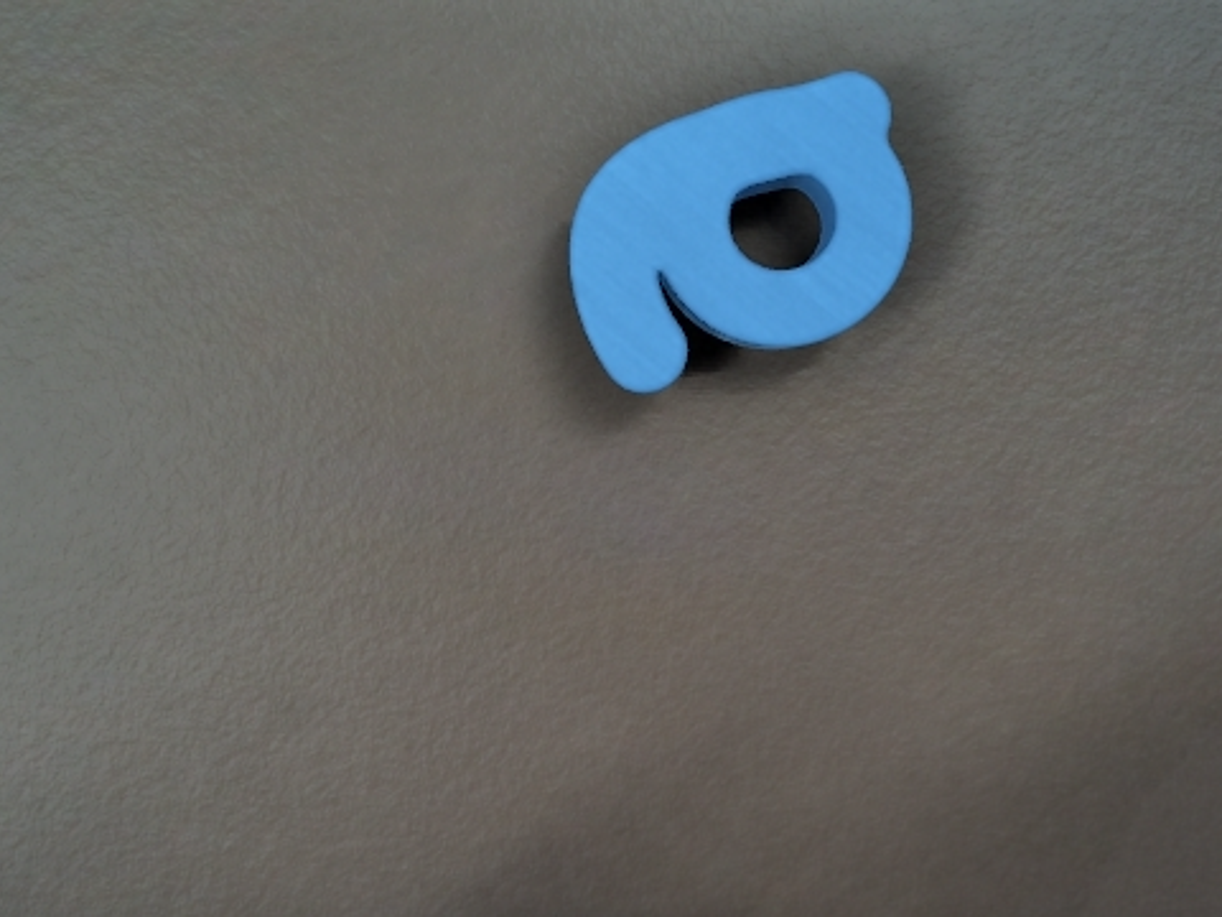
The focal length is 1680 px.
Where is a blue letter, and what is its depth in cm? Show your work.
Location: (665, 217)
Edges: (573, 282), (906, 180)
Apparent size = sqrt((906 - 573)**2 + (282 - 180)**2) = 348 px
Actual size ~ 3.1 cm
Distance = focal length * actual size / apparent size = 1680 * 3.1 / 348 = 15.0 cm
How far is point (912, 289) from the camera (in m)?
0.16
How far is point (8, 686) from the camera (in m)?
0.16
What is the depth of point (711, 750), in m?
0.16
